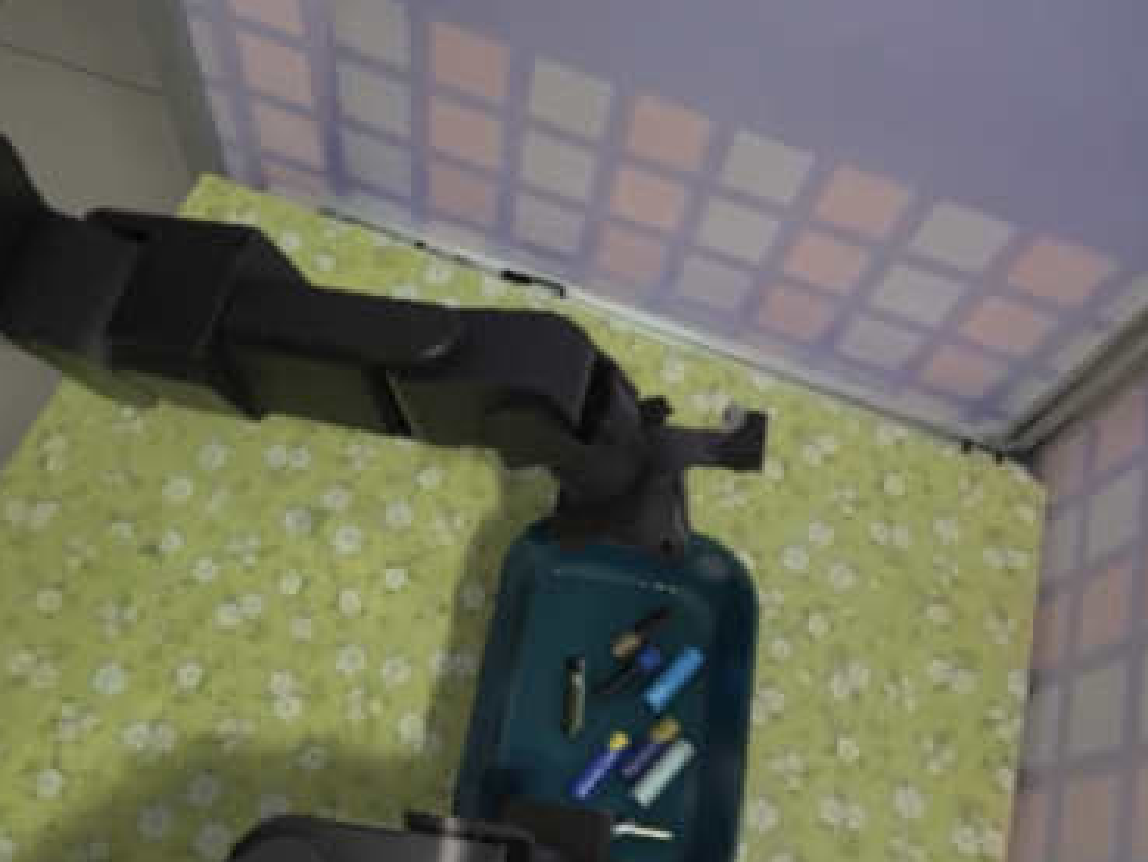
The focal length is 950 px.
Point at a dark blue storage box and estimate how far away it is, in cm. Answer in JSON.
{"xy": [527, 630], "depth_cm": 65.3}
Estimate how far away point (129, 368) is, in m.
0.590
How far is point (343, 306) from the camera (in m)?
0.546
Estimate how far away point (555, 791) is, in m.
0.610
